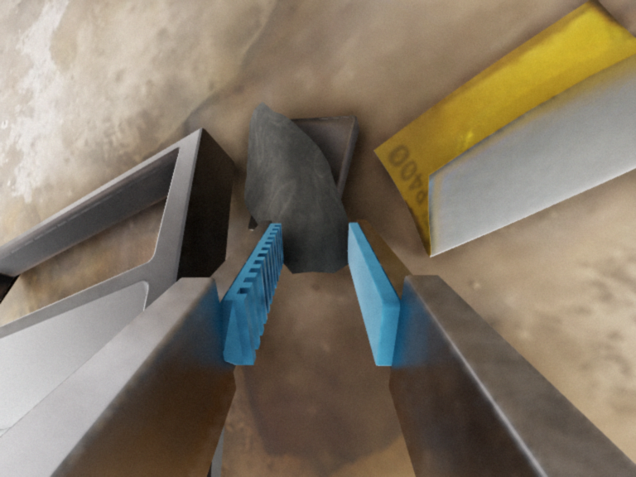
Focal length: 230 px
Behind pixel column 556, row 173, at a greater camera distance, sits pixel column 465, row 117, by 3 cm.
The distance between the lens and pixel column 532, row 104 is 10 cm.
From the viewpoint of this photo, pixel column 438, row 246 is 9 cm away.
